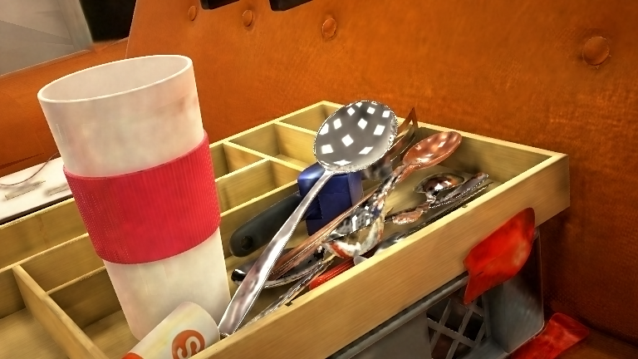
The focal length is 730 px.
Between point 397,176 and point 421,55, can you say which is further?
point 421,55

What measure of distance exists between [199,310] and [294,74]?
1.600 feet

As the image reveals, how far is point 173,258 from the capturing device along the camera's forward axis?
1.434 ft

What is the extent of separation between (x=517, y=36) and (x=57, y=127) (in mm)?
401

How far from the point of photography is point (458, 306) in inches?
22.90

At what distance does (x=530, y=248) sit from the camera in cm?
53.5

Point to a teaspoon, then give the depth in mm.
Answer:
(438, 183), 582 mm

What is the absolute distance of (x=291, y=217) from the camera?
50.7 cm

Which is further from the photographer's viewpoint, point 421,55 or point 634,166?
point 421,55

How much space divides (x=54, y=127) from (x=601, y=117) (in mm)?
395

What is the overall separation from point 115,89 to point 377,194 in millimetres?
205

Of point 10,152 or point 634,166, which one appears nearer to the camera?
point 634,166

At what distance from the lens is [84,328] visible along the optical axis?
0.498m

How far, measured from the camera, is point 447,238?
0.485m

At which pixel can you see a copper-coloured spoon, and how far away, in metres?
(433, 150), 0.623 metres

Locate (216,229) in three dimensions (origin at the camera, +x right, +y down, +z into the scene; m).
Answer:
(-0.065, 0.032, 0.463)

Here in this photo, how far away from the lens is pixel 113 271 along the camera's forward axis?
448 millimetres

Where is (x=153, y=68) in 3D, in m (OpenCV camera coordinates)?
(-0.106, -0.071, 0.469)

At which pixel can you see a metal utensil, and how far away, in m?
(367, 121), 0.591 m

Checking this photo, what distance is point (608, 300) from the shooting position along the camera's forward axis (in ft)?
1.924
